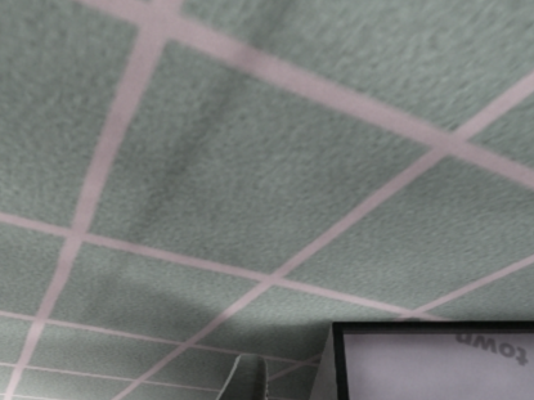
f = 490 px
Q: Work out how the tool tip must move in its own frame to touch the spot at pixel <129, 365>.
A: In the gripper's own frame, the offset from the fingertips to the spot at pixel <129, 365> is 8.6cm to the left, 1.9cm down and 3.8cm forward.
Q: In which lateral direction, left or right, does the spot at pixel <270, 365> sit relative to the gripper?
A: The side of the gripper that the spot at pixel <270, 365> is on is the left.
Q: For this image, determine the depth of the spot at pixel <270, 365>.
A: The spot at pixel <270, 365> sits 15.6cm from the camera.
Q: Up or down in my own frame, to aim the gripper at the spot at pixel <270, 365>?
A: To aim directly at the spot at pixel <270, 365>, the end effector must shift, in its own frame, down.
